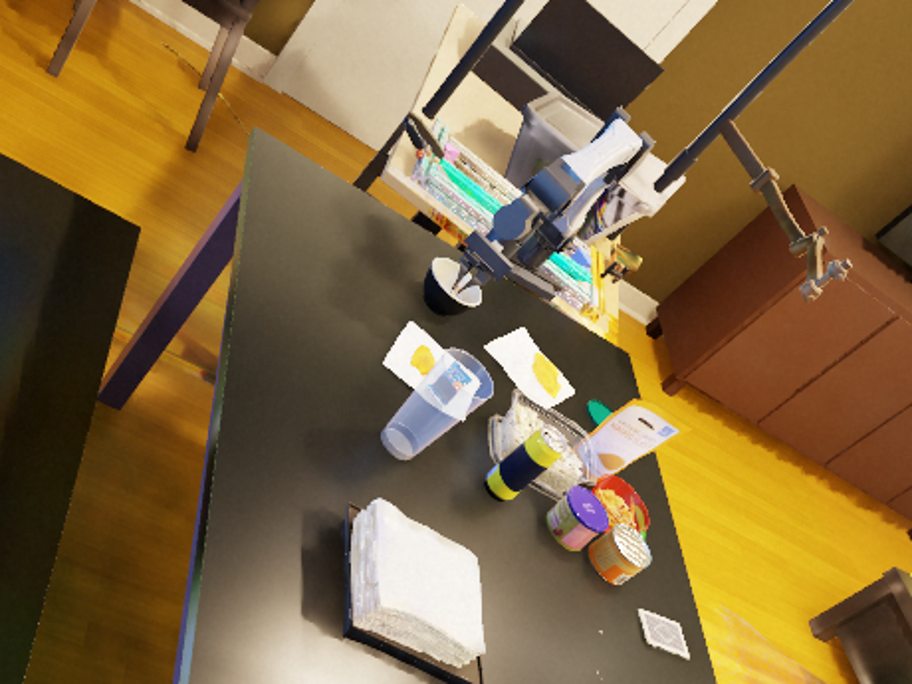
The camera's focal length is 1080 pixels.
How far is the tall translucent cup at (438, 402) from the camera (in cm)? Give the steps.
Actual span ≈ 19.1 cm
Opposite edges: (389, 451), (479, 362)
Span in the image = √((479 - 389)² + (451 - 362)²) = 127 px
Distance = focal length · actual span / span in the image = 1080 · 19.1 / 127 = 162.4 cm
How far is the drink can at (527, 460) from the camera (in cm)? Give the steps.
Actual span ≈ 14.9 cm
Opposite edges: (489, 494), (560, 433)
Span in the image = √((560 - 489)² + (494 - 433)²) = 94 px
Distance = focal length · actual span / span in the image = 1080 · 14.9 / 94 = 171.2 cm
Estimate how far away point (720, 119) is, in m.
2.513
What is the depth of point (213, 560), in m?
1.308
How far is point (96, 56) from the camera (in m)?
3.225
